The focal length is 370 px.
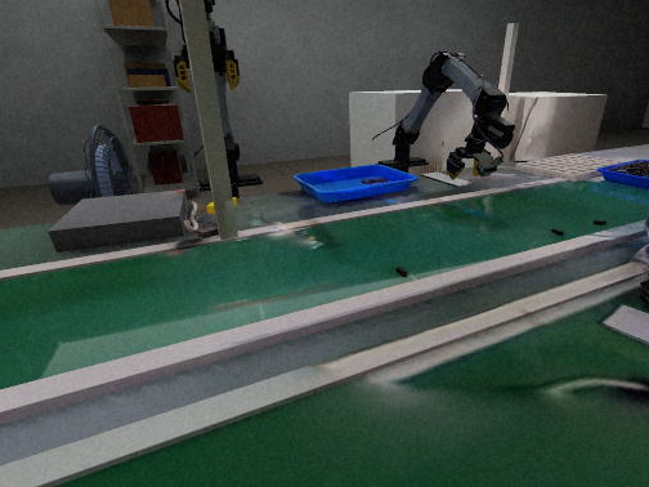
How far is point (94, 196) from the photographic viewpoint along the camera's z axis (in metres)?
1.303

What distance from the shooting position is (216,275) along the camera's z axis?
0.725 m

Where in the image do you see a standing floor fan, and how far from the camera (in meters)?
(65,193), 1.276 meters

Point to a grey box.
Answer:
[151,220]

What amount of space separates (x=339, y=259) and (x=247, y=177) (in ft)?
2.255

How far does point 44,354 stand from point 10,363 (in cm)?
3.6

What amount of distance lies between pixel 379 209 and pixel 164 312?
0.624 metres

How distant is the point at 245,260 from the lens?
2.551 feet

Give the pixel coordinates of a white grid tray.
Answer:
(577, 168)

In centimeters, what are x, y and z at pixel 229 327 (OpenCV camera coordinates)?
(-14.1, 12.8, 56.5)

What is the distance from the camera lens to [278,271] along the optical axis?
728 millimetres

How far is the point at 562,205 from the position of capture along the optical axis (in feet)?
3.350

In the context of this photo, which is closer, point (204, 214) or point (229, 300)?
point (229, 300)

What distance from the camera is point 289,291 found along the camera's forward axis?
653 mm

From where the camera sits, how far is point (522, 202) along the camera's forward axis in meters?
1.056

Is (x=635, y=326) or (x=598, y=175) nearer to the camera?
(x=635, y=326)

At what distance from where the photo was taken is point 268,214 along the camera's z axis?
1.035 m

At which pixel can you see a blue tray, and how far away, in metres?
(339, 179), 1.337 metres

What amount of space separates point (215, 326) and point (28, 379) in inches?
8.95

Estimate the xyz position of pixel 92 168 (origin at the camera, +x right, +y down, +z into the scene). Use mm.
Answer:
(-692, -225, 1159)

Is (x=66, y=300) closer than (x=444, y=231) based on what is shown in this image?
Yes

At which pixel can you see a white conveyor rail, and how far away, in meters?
[84, 262], 0.791 meters
